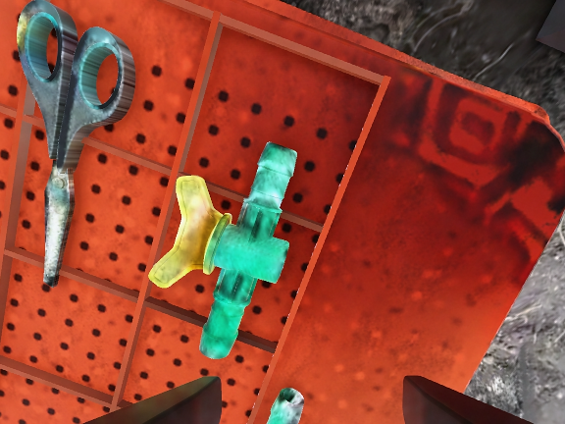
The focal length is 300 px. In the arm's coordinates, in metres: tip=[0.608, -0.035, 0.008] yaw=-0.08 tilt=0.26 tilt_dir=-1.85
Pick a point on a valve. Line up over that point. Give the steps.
Valve: pixel (196, 238)
Where the gripper would land: (324, 250)
Gap right in the image ≈ -0.056 m
Gap up in the image ≈ 0.013 m
Image right, in the arm's axes = (cos(yaw), sin(yaw)) = (cos(-0.08), sin(-0.08)) = (0.997, -0.080)
Image up, in the arm's axes = (-sin(yaw), cos(yaw)) = (0.080, 0.997)
Move = gap right × image right + gap up × image up = -0.056 × (0.997, -0.080) + 0.013 × (0.080, 0.997) = (-0.055, 0.017) m
Goal = tip + move = (0.608, -0.035) + (-0.055, 0.017) = (0.553, -0.018) m
Length of the move = √((-0.055)² + 0.017²) = 0.058 m
Lined up before moving (within 0.02 m)? 0.058 ≥ 0.02, so no
